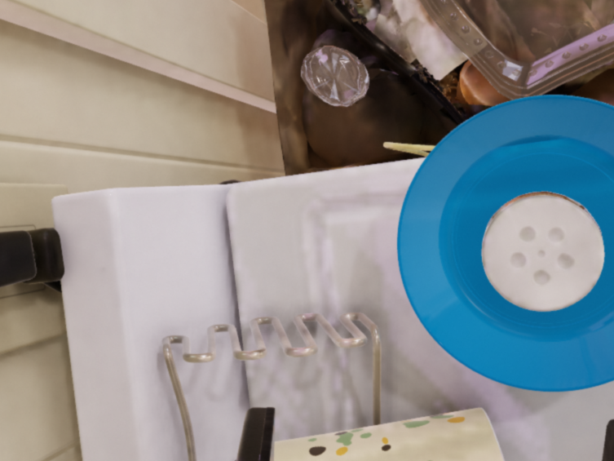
What's the depth of the potato masher at x=214, y=329 in this frame in millimeters? Answer: Approx. 348 mm.
From this vantage point, how far off is the point at x=485, y=269 in millimeters? Answer: Approx. 241 mm.
If I'm looking through this camera, how far away is the point at x=498, y=218 in millimeters? Answer: Approx. 239 mm.
Report the depth value at the point at x=31, y=100. [millimeters] Answer: Approx. 382 mm.
hey which is further back, the point at x=554, y=410 or the point at x=168, y=101 Answer: The point at x=168, y=101.
What's the 3D distance the potato masher at x=214, y=329 to the point at x=436, y=458 in millimeters? Answer: Approx. 127 mm.
